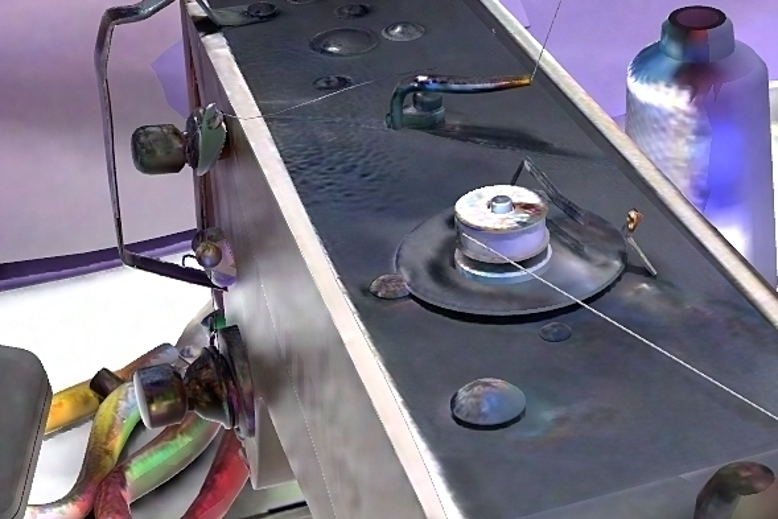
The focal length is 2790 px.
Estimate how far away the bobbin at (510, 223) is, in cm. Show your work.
Real size: about 2.1 cm
Edge pixels: (458, 223), (545, 223)
Apparent size = 545 - 458 = 87 px
Distance from the camera = focal length * real size / apparent size = 2790 * 2.1 / 87 = 67.3 cm
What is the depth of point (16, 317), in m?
1.08
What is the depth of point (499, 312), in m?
0.65
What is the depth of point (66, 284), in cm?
110.6
